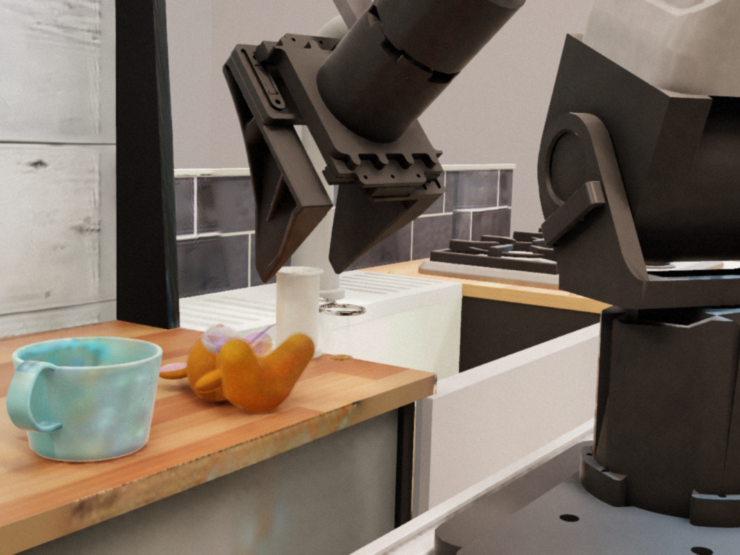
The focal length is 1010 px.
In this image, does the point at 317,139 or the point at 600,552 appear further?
the point at 317,139

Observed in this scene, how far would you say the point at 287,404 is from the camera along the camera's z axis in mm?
491

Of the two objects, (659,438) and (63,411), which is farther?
(63,411)

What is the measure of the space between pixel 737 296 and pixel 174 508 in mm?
246

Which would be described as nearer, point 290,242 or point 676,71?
point 676,71

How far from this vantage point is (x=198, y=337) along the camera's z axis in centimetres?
64.4

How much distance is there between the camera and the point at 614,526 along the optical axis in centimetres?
29.8

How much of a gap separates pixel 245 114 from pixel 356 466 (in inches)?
7.80

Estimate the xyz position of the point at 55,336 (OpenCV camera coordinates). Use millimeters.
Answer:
(-197, 37, 636)

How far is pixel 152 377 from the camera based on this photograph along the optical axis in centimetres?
40.9

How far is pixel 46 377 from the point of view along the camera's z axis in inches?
15.28

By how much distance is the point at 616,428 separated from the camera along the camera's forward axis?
31.6 cm

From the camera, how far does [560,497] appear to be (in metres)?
0.32

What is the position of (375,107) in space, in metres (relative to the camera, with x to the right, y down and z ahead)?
(0.003, -0.086, 0.512)

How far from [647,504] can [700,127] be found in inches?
4.57

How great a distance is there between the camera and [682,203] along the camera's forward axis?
305mm

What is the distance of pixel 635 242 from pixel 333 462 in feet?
0.86
